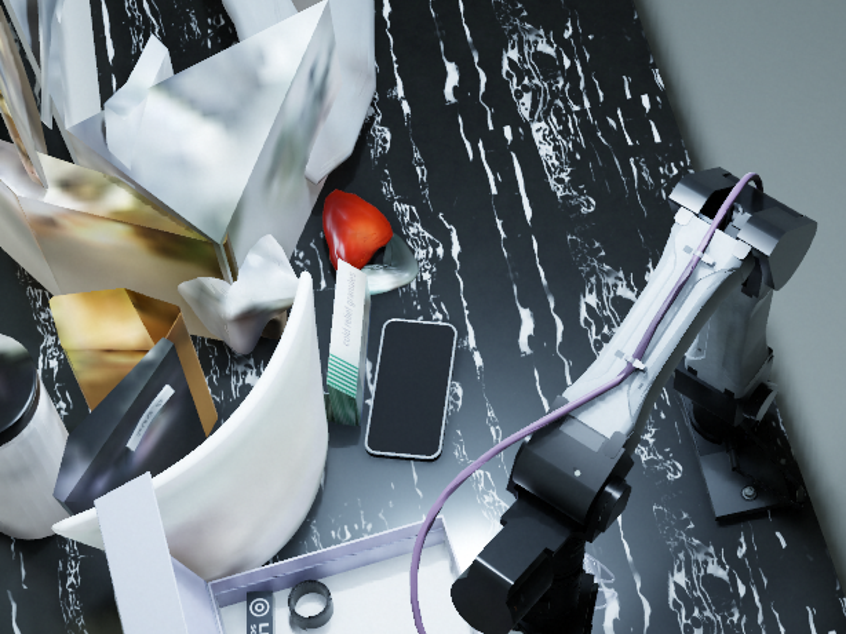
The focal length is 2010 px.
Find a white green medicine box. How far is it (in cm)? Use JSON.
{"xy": [349, 378], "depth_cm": 189.5}
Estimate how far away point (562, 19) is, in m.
2.161
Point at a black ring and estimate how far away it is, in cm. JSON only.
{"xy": [296, 594], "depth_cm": 186.0}
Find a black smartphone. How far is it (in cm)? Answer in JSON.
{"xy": [401, 426], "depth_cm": 194.5}
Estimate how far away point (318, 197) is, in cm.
206.8
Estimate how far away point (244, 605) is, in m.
1.872
